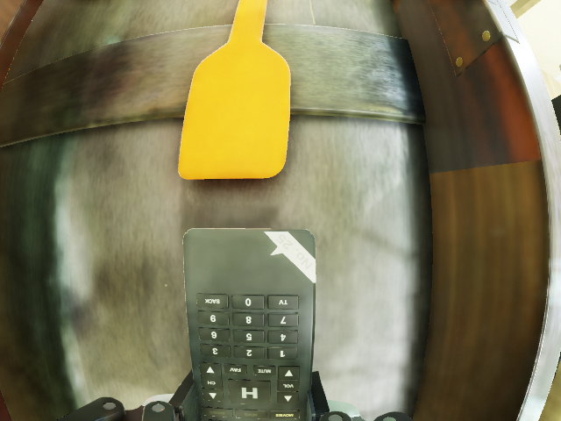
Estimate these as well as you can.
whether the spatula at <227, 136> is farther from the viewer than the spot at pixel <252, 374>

yes

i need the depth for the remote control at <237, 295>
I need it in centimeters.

approx. 9.9cm

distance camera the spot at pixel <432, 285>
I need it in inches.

approx. 5.6in

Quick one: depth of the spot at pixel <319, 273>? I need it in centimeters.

approx. 14.3cm

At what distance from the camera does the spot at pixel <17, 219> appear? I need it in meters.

approx. 0.137m

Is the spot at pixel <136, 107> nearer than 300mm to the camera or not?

yes

